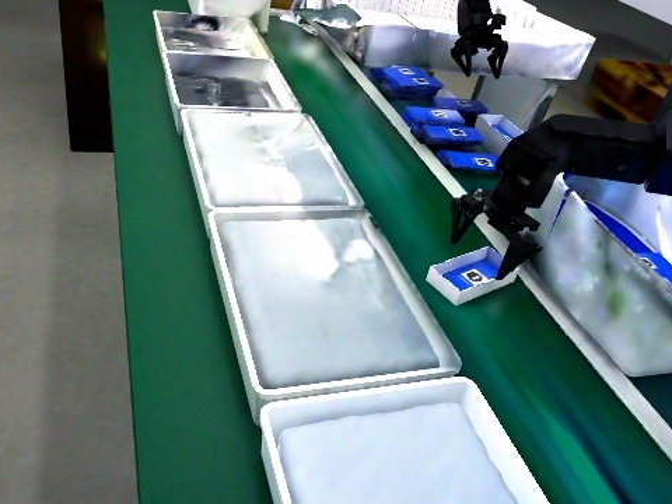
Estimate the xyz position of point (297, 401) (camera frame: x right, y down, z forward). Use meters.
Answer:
(-0.041, 0.159, 0.655)

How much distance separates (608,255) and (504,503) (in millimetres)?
450

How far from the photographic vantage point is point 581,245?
0.952 metres

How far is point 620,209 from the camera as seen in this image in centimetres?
125.6

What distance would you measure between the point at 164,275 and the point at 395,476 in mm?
447

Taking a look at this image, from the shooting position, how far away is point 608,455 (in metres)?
0.751

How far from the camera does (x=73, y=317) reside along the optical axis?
177.0 centimetres

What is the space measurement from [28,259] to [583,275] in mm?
1661

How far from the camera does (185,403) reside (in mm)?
705

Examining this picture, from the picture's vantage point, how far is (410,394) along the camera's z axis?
70.4cm

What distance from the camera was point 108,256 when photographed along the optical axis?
2.010 metres

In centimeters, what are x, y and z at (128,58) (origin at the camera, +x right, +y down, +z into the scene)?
(-50.3, -47.0, 150.3)

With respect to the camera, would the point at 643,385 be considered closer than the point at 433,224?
Yes

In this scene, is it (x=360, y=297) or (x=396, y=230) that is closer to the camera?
(x=360, y=297)

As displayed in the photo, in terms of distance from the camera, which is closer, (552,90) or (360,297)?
(360,297)

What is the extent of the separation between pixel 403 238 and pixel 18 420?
3.426 ft

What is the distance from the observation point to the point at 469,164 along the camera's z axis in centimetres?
130.5

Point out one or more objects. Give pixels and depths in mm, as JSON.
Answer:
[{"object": "plastic bin", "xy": [230, 25], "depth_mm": 1711}, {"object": "white tray", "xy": [490, 256], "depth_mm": 1047}]
